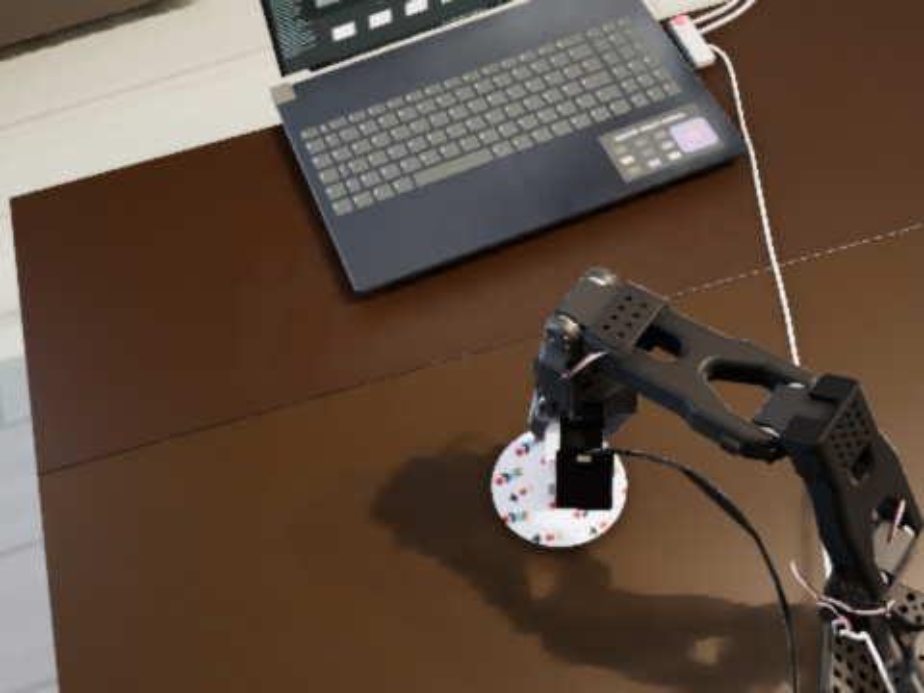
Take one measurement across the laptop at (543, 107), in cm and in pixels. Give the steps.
Physical size ≈ 35.8 cm
Edge pixels: (313, 192), (683, 56)
Size in pixels = √((683 - 313)² + (192 - 56)²) = 394 px
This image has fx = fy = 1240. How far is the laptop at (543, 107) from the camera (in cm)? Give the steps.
Depth = focal length × physical size / size in pixels = 1240 × 35.8 / 394 = 112.7 cm
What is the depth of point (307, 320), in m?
1.043
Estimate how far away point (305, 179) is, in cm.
112.9
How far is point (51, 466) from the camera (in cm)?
99.7
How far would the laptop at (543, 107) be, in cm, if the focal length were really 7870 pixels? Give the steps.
Depth = focal length × physical size / size in pixels = 7870 × 35.8 / 394 = 715.1 cm
